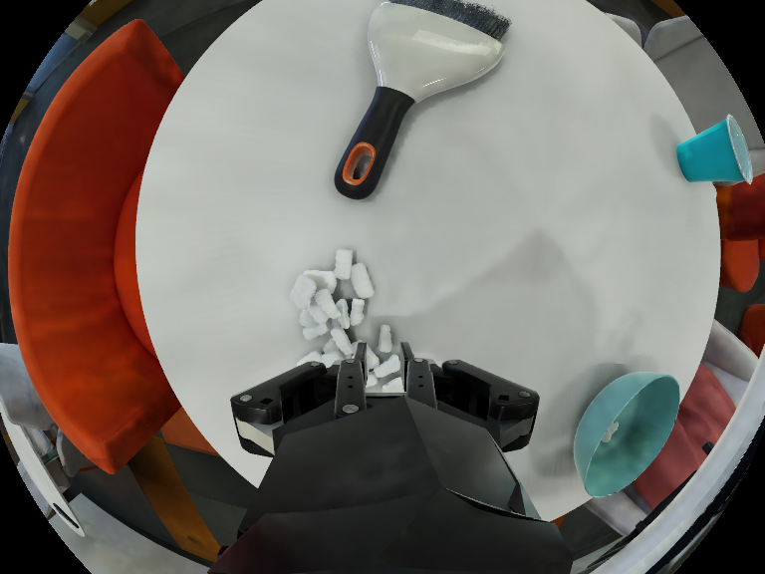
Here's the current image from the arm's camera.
Prompt: Whether the white brush at pixel 425,66 is to the gripper's right. Return a boolean.
Response: true

Prompt: For alignment with the teal bowl at pixel 651,407, is a left correction of the hand required? Return a boolean.
Response: false

Prompt: Distance of the surface at 208,359 from the gripper fingertips, in centimeters?
Response: 20.2cm

Prompt: Is the surface at 468,264 left or right of the gripper, and by how much, in centimeters?
Response: 7.6cm right

Prompt: How do I reposition the tool tip sideways and up or down so it's aimed at the surface at 641,411, in centimeters?
Response: 36.1cm right and 12.8cm down

